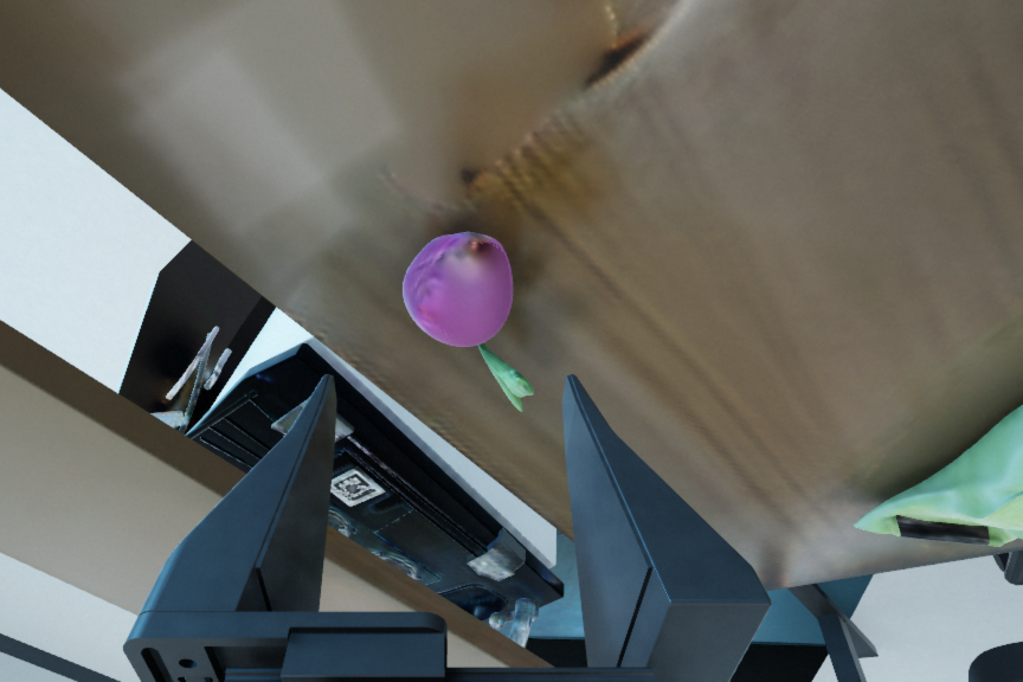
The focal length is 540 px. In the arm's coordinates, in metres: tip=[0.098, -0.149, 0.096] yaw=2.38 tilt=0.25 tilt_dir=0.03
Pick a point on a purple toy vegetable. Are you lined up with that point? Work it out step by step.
Purple toy vegetable: pixel (457, 304)
Going straight down, the gripper lands at: (475, 272)
Gap right in the picture ≈ -0.005 m
Gap up in the picture ≈ -0.009 m
Picture right, in the arm's axes = (cos(yaw), sin(yaw)) = (cos(2.38), sin(2.38)) = (-0.724, 0.690)
Picture up, in the arm's axes = (-sin(yaw), cos(yaw)) = (-0.690, -0.724)
Move = gap right * picture right + gap up * picture up = -0.005 * (-0.724, 0.690) + (-0.009) * (-0.690, -0.724) = (0.010, 0.003) m
Goal = tip + move = (0.098, -0.149) + (0.010, 0.003) = (0.108, -0.146) m
Length of the move = sqrt(0.010^2 + 0.003^2) = 0.010 m
Lined up (within 0.02 m)? 0.010 < 0.02, so yes
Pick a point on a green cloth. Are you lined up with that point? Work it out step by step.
Green cloth: pixel (946, 506)
Going straight down, the gripper lands at: (475, 272)
Gap right in the picture ≈ 0.248 m
Gap up in the picture ≈ -0.120 m
Picture right, in the arm's axes = (cos(yaw), sin(yaw)) = (cos(2.38), sin(2.38)) = (-0.724, 0.690)
Picture up, in the arm's axes = (-sin(yaw), cos(yaw)) = (-0.690, -0.724)
Move = gap right * picture right + gap up * picture up = 0.248 * (-0.724, 0.690) + (-0.120) * (-0.690, -0.724) = (-0.097, 0.258) m
Goal = tip + move = (0.098, -0.149) + (-0.097, 0.258) = (0.001, 0.109) m
Length of the move = sqrt((-0.097)^2 + 0.258^2) = 0.276 m
Lined up (within 0.02 m)? 0.276 >= 0.02, so no
